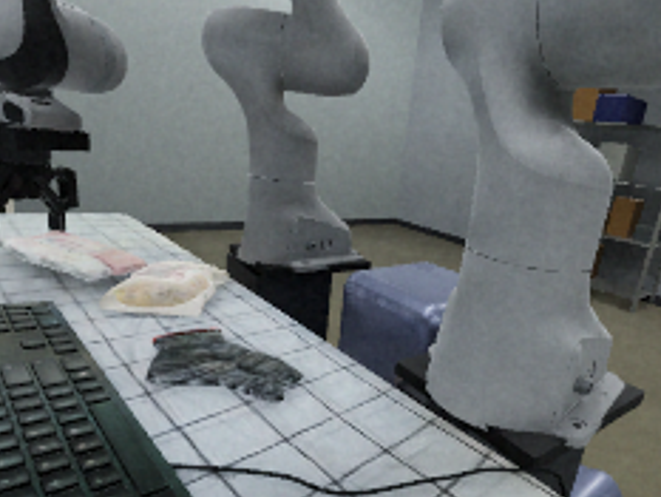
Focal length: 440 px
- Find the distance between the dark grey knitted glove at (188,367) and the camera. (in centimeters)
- It's about 41.6cm away.
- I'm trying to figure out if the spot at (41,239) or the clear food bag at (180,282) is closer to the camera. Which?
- The clear food bag at (180,282) is closer.
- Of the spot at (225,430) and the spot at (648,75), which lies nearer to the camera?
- The spot at (648,75), I think.
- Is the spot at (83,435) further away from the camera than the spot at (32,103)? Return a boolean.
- False
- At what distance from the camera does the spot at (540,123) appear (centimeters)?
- Roughly 32.4cm.
